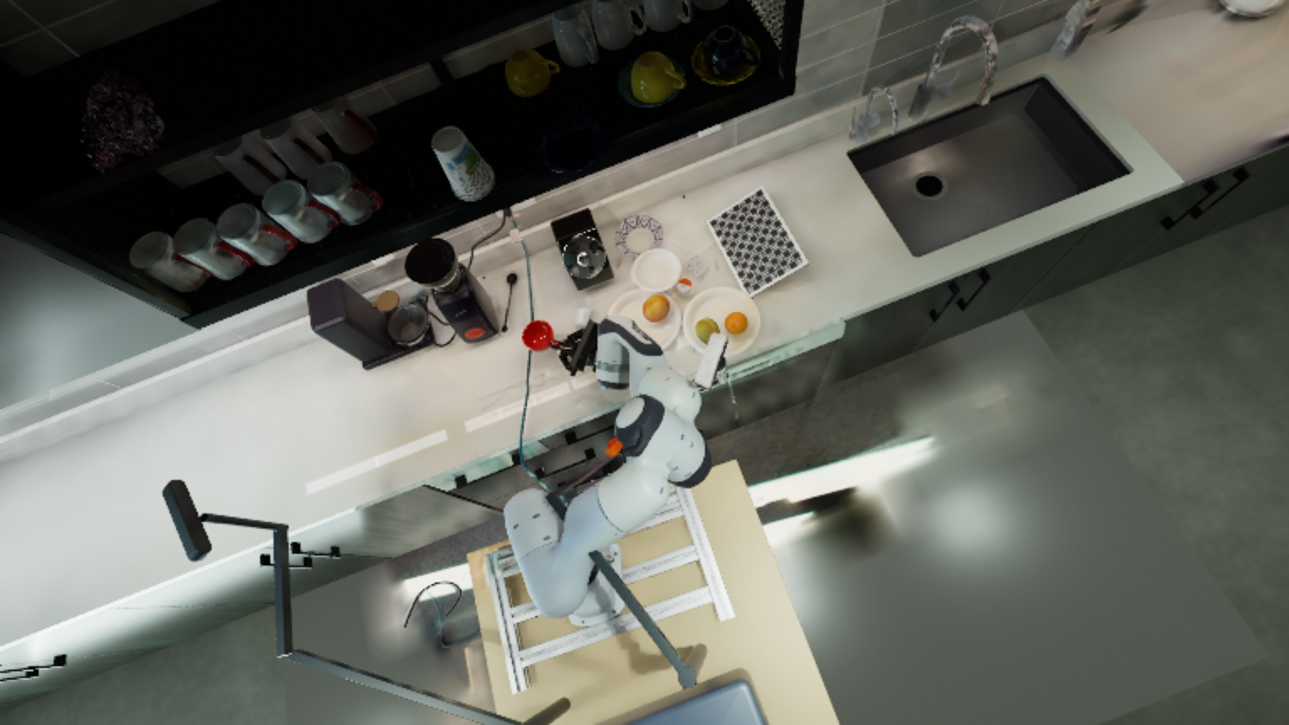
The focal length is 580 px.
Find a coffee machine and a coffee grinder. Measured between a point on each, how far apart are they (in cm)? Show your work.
Coffee machine: pixel (354, 316), depth: about 163.8 cm
Coffee grinder: pixel (469, 291), depth: about 164.8 cm
Difference in the image plane: about 32.5 cm
Depth difference = 164.8 - 163.8 = 1.0 cm
Distance = sqrt(difference in the image plane^2 + depth difference^2) = sqrt(32.5^2 + 1.0^2) = 32.5 cm
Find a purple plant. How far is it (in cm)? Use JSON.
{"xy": [126, 121], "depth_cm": 83.5}
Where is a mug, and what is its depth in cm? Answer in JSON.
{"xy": [260, 242], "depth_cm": 111.6}
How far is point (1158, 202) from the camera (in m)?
1.79
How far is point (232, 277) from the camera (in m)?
1.17
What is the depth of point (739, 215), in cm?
178.6
